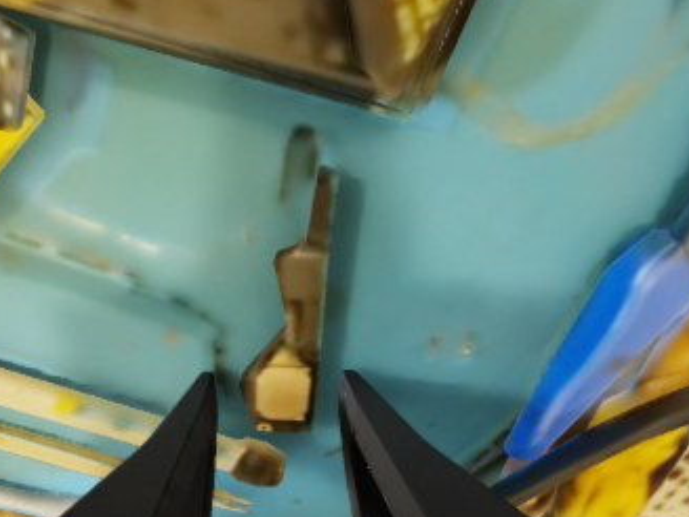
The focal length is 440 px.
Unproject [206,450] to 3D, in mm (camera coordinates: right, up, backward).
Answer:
(-32, -44, -89)

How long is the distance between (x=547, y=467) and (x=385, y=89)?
3.55 inches

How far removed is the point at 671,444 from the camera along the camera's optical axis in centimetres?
10.6

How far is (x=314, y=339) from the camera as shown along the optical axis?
0.311 ft

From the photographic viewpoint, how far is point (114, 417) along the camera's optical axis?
93mm

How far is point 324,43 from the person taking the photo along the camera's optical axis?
0.07 m

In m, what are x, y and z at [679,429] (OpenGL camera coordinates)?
(0.065, -0.037, -0.106)

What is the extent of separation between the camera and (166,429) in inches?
2.75

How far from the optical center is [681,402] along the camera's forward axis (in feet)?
0.32

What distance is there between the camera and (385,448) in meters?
0.07

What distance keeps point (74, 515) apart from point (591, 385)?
0.10m

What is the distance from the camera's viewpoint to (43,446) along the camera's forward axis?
0.324 ft
